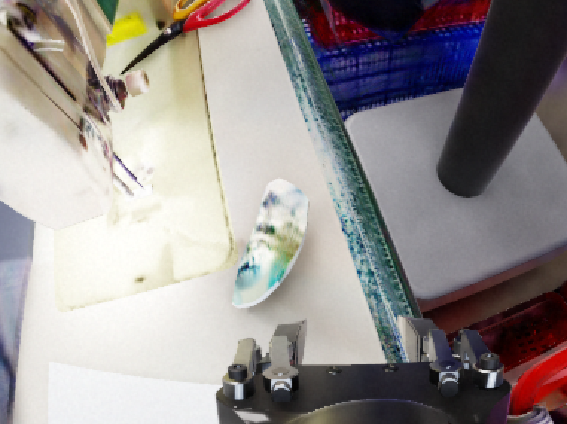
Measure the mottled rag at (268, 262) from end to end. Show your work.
Real span ≈ 9.1 cm
Edges: (254, 304), (294, 186)
Span in pixels = √((294 − 254)² + (304 − 186)²) = 125 px
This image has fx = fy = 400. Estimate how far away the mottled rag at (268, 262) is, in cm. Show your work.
Distance from the camera = focal length × real span ÷ span in pixels = 400 × 9.1 ÷ 125 = 29.1 cm
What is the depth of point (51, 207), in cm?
21.9
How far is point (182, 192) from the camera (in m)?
0.34
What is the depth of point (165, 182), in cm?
34.7
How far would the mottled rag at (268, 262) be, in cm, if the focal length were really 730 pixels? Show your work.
Distance from the camera = focal length × real span ÷ span in pixels = 730 × 9.1 ÷ 125 = 53.1 cm
